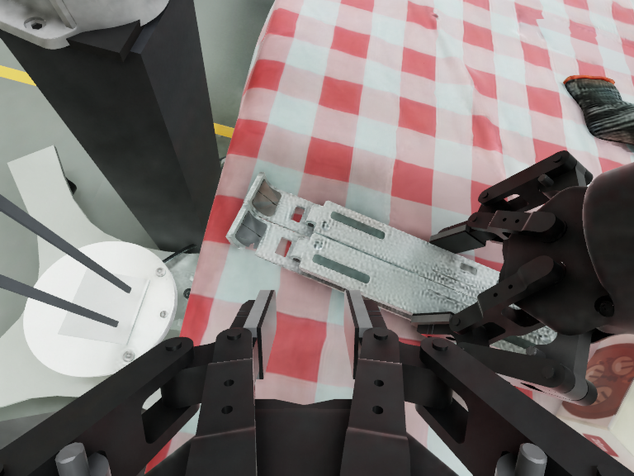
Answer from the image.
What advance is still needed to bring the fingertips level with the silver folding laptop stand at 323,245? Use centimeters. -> 9.7
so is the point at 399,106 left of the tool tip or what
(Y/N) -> N
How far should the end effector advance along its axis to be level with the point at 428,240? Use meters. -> 0.134
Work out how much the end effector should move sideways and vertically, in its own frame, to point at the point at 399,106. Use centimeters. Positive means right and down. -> [+8.7, -11.7]
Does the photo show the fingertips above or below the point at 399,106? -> below
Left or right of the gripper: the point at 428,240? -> right
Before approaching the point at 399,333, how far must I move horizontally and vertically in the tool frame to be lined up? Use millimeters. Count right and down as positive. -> [+65, +59]
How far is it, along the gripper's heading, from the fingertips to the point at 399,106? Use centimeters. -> 21.9
